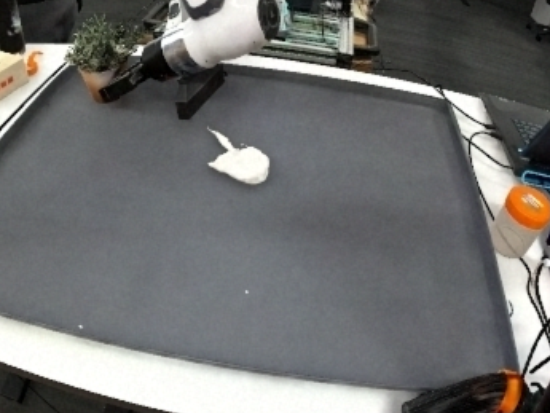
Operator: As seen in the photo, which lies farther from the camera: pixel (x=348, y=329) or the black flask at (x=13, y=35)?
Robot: The black flask at (x=13, y=35).
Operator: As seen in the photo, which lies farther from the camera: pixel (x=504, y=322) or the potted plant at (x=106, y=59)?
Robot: The potted plant at (x=106, y=59).
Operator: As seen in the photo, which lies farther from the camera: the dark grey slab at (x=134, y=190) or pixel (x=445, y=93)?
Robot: Pixel (x=445, y=93).
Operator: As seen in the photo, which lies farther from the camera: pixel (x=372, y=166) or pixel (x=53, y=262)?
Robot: Pixel (x=372, y=166).
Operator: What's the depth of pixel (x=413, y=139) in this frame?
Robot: Approximately 74.1 centimeters.
